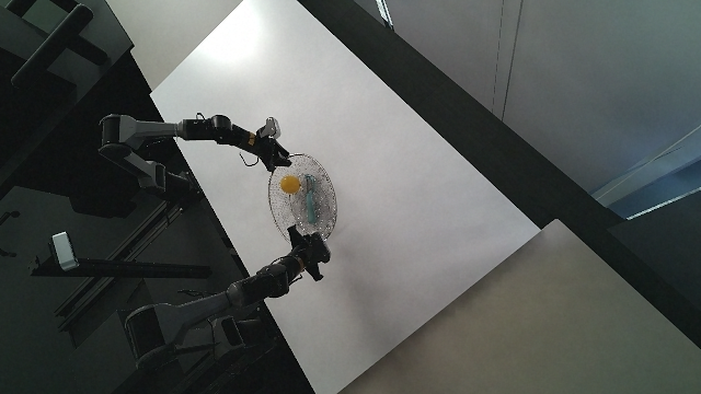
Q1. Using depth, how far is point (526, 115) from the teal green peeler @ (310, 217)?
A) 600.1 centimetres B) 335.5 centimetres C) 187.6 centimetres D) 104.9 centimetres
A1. D

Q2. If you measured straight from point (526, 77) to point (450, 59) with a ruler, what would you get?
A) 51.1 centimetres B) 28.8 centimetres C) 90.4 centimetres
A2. A

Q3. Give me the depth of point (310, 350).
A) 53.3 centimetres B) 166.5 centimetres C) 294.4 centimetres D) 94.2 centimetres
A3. D

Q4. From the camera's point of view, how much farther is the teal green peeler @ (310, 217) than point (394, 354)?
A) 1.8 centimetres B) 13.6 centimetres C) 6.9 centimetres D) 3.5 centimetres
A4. B

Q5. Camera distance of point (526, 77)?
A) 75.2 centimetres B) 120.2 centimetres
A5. B

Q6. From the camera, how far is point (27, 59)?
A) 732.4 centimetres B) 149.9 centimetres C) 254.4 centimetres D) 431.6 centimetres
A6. B

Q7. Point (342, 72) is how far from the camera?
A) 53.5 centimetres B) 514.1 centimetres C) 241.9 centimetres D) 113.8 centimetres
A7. D

